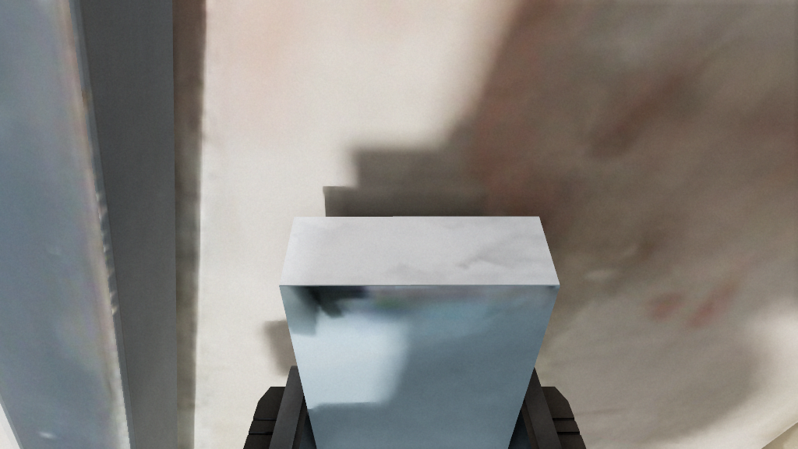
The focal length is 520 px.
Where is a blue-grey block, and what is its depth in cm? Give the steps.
Position in the image: (431, 328)
Opposite edges: (290, 332), (545, 332)
Size in pixels = 545 - 290 = 255 px
Real size ≈ 5.0 cm
Distance from the camera = focal length · real size / size in pixels = 520 · 5.0 / 255 = 10.2 cm
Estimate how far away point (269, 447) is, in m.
0.114
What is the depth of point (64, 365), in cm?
11.8
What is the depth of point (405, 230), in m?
0.104
